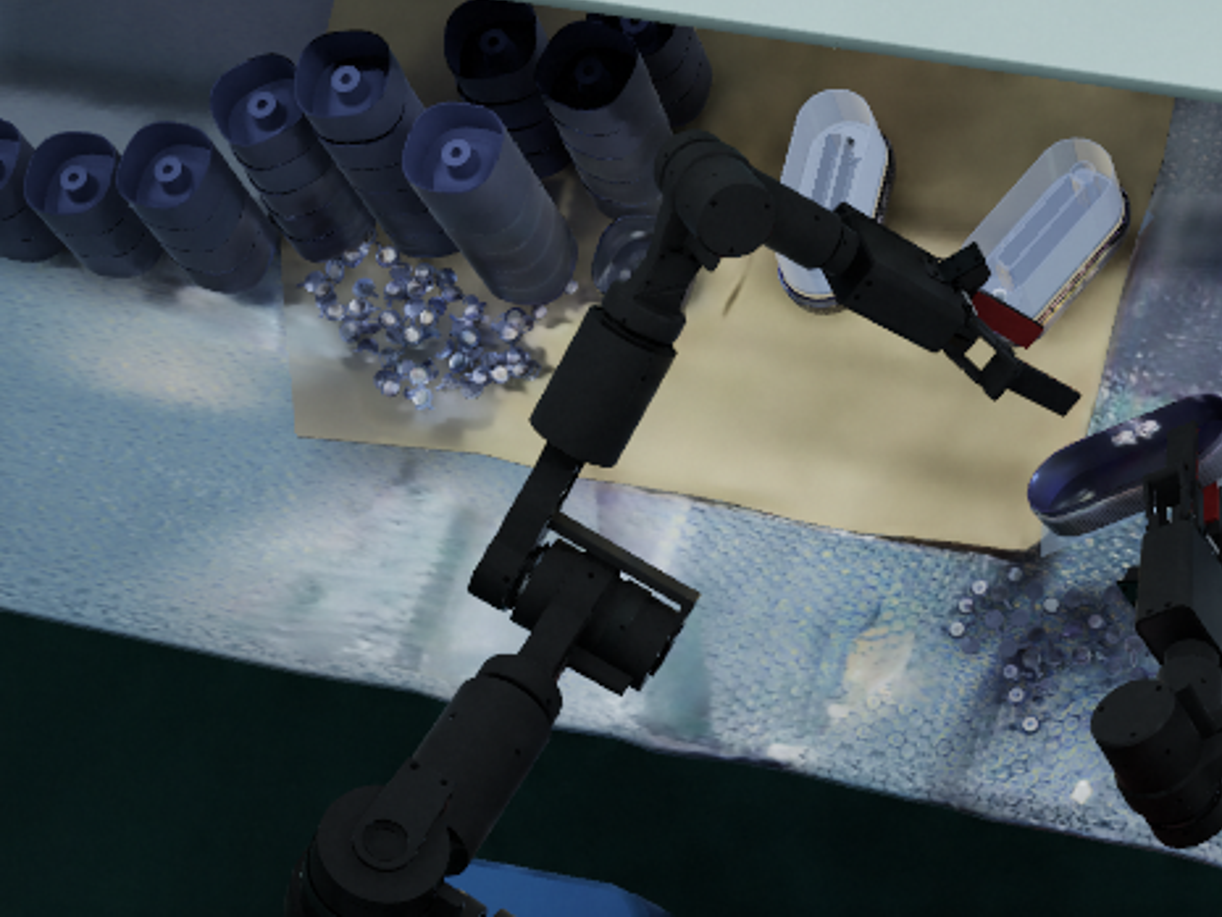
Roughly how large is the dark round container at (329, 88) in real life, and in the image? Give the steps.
Actual size: about 9.0 cm
Edges: (294, 85), (404, 85)
Apparent size = 404 - 294 = 110 px
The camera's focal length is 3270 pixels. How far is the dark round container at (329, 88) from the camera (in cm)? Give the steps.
Depth = focal length * actual size / apparent size = 3270 * 9.0 / 110 = 267.5 cm
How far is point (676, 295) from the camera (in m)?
2.326
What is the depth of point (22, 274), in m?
2.938
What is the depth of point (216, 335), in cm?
287.5
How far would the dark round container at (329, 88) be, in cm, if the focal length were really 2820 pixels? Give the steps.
Depth = focal length * actual size / apparent size = 2820 * 9.0 / 110 = 230.7 cm
